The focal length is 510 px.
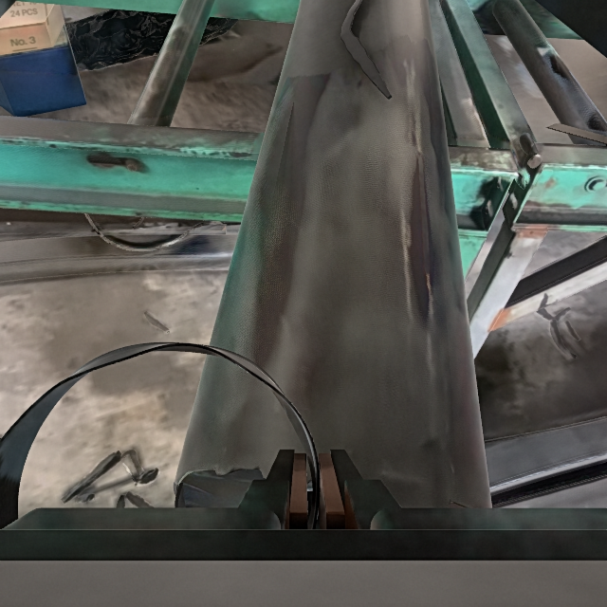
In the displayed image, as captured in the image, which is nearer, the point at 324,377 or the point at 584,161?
the point at 324,377

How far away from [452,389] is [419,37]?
1.101ft

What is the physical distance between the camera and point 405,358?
21.8cm

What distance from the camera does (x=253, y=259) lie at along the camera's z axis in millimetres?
279

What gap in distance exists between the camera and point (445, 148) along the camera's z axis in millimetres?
356

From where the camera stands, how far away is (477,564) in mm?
32

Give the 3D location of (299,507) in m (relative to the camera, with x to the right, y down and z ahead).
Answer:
(-0.001, 0.035, 0.086)

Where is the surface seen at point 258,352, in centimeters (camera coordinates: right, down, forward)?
(-2.0, 2.2, 22.9)

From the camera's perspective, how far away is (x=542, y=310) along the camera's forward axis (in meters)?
1.397

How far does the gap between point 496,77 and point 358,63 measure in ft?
1.604

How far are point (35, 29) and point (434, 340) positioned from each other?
191.2 centimetres

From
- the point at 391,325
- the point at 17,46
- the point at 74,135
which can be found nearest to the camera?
the point at 391,325

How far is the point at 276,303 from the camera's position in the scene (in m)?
0.243

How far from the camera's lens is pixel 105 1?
3.136 feet

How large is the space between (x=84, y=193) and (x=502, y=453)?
0.806m

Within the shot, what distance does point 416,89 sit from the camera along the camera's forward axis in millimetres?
369

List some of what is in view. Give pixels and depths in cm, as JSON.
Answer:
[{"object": "thin dark bent strip", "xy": [367, 69], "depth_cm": 35.0}, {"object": "dark scrap strips", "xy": [104, 466], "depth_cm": 105.5}, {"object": "blue box", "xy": [24, 62], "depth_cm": 168.5}]

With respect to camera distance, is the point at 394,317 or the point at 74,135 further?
the point at 74,135
